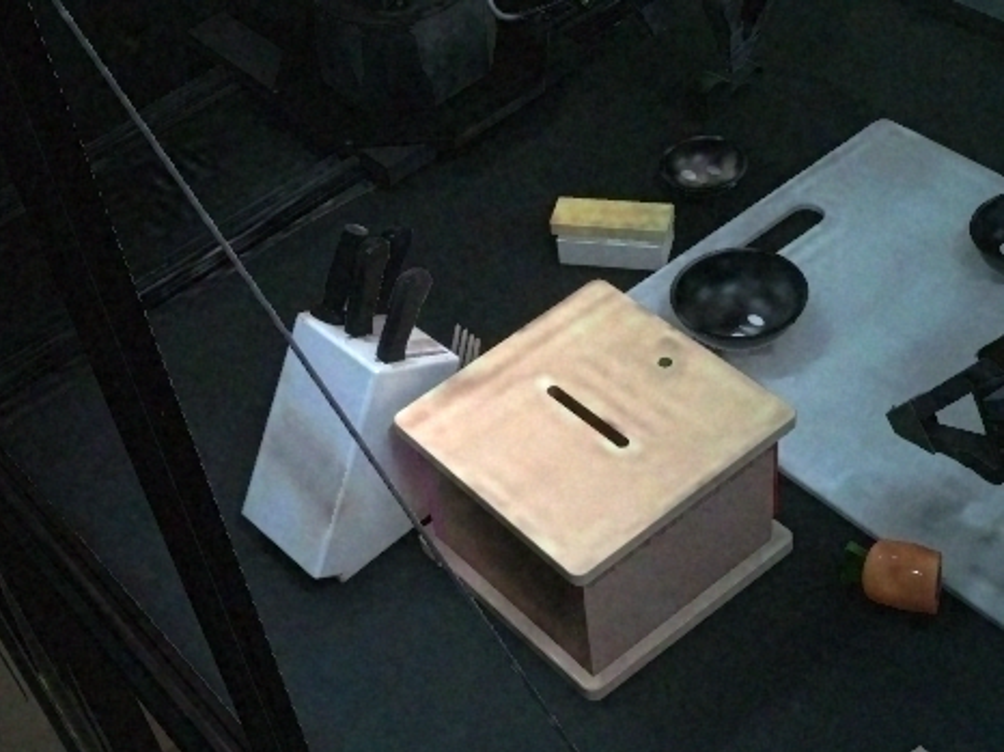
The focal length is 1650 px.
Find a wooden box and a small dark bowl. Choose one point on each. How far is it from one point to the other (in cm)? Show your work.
Wooden box: at (546, 444), depth ≈ 84.2 cm
Small dark bowl: at (720, 169), depth ≈ 112.5 cm
Offset in the image plane ≈ 23.8 cm
Depth offset = 112.5 - 84.2 = 28.3 cm
Distance = √(offset in the image plane² + depth offset²) = √(23.8² + 28.3²) = 37.0 cm
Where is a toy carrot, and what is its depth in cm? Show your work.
Location: (916, 591)
Edge pixels: (842, 566), (941, 580)
Size in pixels = √((941 - 842)² + (580 - 566)²) = 100 px
Actual size ≈ 4.9 cm
Distance from the camera = focal length · actual size / size in pixels = 1650 · 4.9 / 100 = 80.9 cm
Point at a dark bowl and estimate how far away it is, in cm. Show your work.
Location: (768, 294)
Edge pixels: (670, 299), (807, 299)
Size in pixels = 807 - 670 = 137 px
Actual size ≈ 8.0 cm
Distance from the camera = focal length · actual size / size in pixels = 1650 · 8.0 / 137 = 96.4 cm
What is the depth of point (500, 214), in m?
1.144
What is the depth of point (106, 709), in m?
1.525
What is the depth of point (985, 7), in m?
1.605
